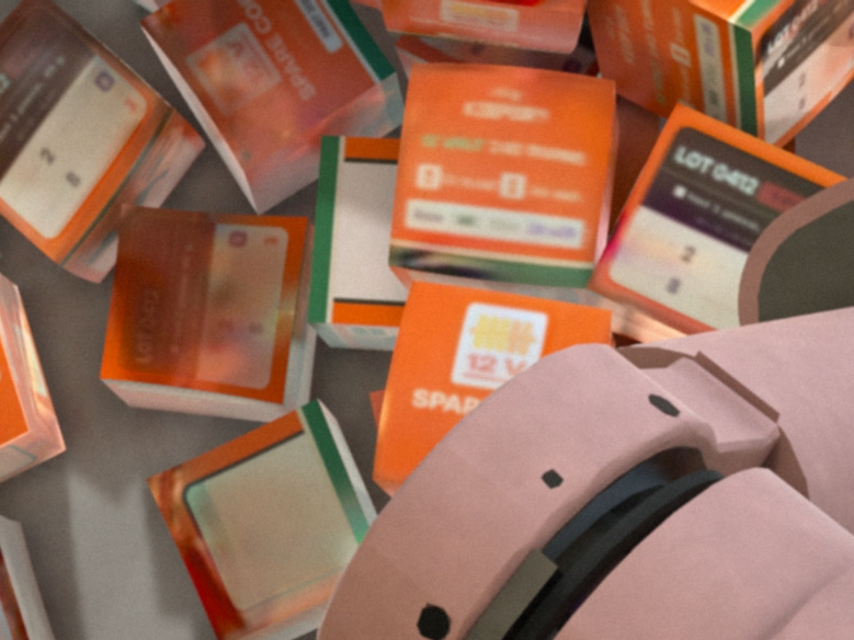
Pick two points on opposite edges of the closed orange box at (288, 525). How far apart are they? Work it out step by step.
Real span ≈ 5.2 cm
Edge pixels: (187, 571), (367, 491)
Span in the image = √((367 − 187)² + (571 − 491)²) = 197 px
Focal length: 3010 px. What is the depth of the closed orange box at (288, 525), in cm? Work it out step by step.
Distance from the camera = focal length × real span ÷ span in the image = 3010 × 5.2 ÷ 197 = 79.5 cm
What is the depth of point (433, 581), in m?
0.343
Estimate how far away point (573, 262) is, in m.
0.705
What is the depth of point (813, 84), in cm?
73.9
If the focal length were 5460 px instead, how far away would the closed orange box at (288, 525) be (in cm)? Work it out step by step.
Distance from the camera = focal length × real span ÷ span in the image = 5460 × 5.2 ÷ 197 = 144.1 cm
